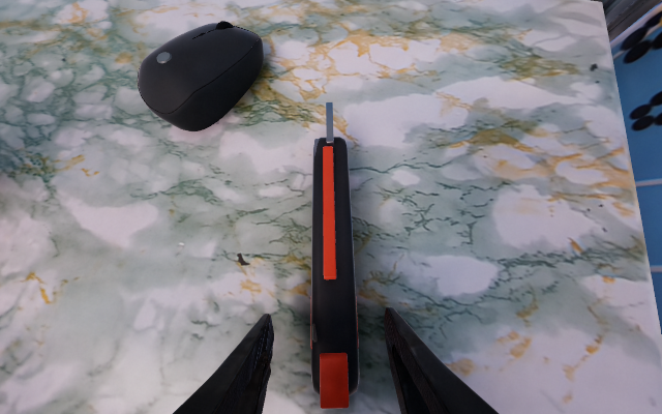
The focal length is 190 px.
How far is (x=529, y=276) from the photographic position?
11.1 centimetres

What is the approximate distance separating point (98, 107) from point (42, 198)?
0.256 ft

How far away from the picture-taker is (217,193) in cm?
13.1

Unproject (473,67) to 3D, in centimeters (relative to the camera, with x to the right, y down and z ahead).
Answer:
(11.7, -11.4, 15.8)

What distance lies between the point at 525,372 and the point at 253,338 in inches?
5.36

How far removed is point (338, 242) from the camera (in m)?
0.087

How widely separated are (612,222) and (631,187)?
31 mm

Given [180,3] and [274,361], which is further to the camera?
[180,3]

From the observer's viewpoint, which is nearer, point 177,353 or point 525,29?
point 177,353

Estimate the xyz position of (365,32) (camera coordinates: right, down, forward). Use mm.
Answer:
(31, -156, 172)

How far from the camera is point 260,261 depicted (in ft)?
0.384

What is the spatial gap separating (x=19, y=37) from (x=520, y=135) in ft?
1.455

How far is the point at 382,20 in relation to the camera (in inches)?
6.94

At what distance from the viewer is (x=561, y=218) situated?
0.396 feet

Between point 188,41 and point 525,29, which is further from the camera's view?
point 525,29

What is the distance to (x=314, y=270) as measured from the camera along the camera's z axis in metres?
0.085

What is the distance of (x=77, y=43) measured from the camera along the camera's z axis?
176mm
